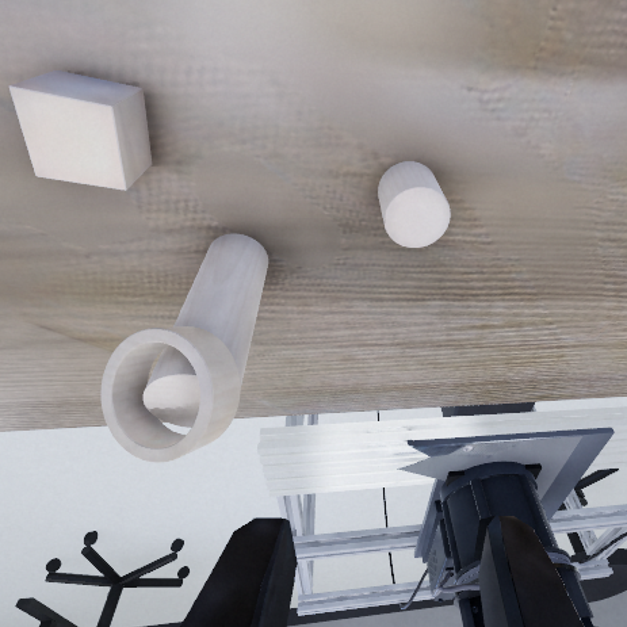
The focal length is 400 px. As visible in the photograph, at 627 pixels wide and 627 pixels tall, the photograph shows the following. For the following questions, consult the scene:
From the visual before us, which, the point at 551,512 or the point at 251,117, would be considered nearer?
the point at 251,117

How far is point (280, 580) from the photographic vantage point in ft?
0.336

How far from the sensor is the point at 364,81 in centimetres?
15.6

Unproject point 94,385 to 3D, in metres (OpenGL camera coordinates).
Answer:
(-0.130, -0.043, -0.286)

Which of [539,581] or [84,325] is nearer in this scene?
[539,581]

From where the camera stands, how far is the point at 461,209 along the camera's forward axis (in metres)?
0.189

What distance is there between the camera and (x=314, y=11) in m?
0.143

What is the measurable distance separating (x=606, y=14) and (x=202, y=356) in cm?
19.6

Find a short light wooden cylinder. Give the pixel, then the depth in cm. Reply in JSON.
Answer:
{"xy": [424, 209], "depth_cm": 15.9}

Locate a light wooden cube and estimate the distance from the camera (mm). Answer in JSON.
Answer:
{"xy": [68, 130], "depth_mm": 153}

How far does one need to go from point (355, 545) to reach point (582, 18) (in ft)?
1.666

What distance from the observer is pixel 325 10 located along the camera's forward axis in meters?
0.143

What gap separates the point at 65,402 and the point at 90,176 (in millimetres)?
187

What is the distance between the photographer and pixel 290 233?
0.205 m

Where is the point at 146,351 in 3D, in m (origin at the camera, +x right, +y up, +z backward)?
(-0.052, -0.011, -0.148)

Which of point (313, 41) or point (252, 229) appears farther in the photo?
point (252, 229)

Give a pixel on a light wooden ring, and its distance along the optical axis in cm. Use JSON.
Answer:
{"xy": [209, 360], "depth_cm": 13.1}

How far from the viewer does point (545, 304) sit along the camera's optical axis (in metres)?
0.226

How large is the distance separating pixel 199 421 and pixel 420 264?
138mm

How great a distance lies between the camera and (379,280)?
22.1 centimetres
